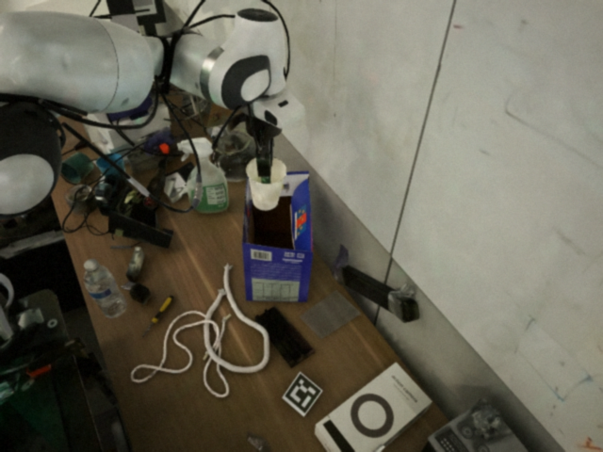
distance from camera to the white strings at <216, 343>?
(1) 11.1 cm (2) 23.7 cm (3) 108.4 cm (4) 50.7 cm
-> (3)
Tell me how far into the scene the white product box at <348, 430> sits, measured from the camera.
(1) 180.8 cm (2) 708.1 cm (3) 91.3 cm (4) 357.7 cm
-> (3)
How far is point <164, 139> from me, looking through this camera?
(1) 255.8 cm (2) 150.2 cm
-> (2)
